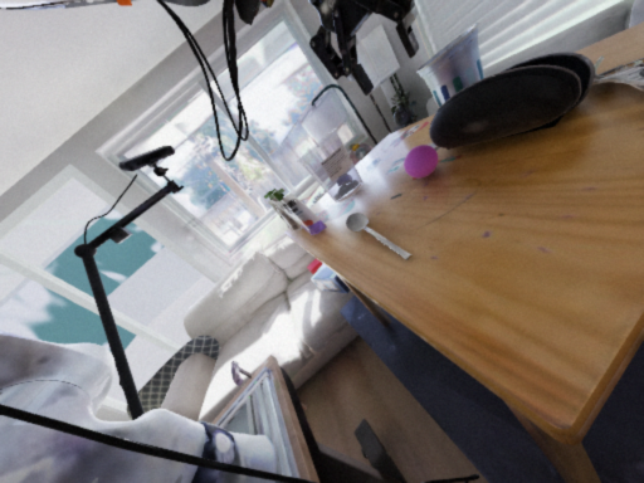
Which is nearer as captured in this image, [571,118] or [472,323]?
[472,323]

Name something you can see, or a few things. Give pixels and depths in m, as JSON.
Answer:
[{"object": "black case", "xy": [561, 82], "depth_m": 0.195}, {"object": "magenta ball", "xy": [425, 154], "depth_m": 0.297}, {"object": "plastic cup", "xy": [337, 174], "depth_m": 0.451}]

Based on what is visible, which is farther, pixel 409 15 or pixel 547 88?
pixel 409 15

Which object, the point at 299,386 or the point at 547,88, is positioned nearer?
the point at 547,88

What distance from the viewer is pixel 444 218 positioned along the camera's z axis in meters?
0.23

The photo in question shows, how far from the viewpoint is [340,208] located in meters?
0.48

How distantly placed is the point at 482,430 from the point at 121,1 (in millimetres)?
960

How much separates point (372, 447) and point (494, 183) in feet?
3.44

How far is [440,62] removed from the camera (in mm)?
330

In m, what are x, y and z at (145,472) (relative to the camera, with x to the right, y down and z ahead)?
(-0.215, 0.281, 0.244)

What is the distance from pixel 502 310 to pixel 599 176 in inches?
5.43

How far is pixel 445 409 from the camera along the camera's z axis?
1.688ft

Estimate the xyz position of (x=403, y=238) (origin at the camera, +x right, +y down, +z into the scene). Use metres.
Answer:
(0.102, -0.004, 0.252)

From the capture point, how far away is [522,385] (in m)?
0.10

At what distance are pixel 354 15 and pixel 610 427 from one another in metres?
0.79

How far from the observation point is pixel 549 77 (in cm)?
19.8

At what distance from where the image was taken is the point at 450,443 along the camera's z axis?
0.74 meters

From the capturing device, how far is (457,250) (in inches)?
7.45
